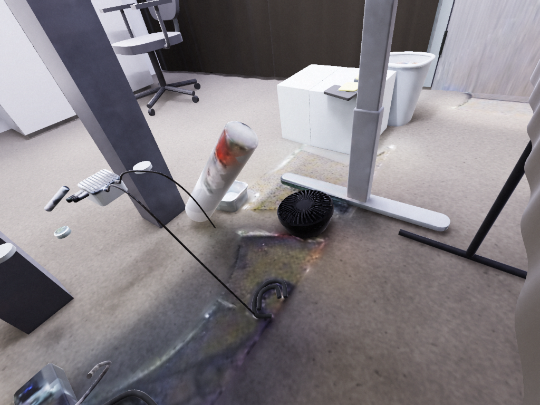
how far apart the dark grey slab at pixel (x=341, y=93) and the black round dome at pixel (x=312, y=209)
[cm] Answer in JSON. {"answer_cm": 55}
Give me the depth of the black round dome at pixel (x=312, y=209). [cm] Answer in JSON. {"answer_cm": 92}
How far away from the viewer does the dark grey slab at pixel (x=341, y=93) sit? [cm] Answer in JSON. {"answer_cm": 112}
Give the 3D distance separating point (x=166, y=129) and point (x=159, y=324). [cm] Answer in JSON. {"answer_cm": 144}
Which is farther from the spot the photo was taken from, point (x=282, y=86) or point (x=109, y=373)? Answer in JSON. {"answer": "point (x=282, y=86)"}
